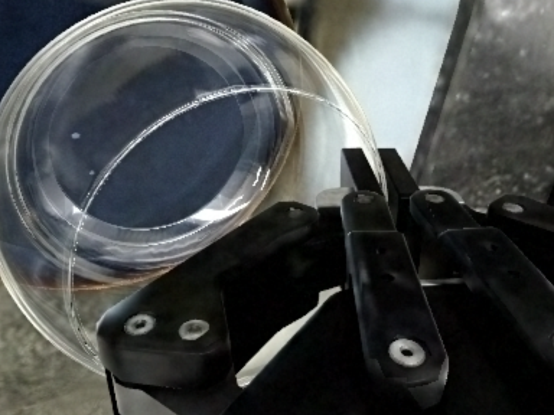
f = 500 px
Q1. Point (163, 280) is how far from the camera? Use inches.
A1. 4.0 inches

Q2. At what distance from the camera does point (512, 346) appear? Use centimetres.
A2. 8.2 centimetres

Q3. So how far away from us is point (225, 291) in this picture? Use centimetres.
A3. 10.1 centimetres

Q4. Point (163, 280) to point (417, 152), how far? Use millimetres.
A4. 156 millimetres

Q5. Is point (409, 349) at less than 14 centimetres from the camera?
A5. Yep

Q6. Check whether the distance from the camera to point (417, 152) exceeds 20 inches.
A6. Nope

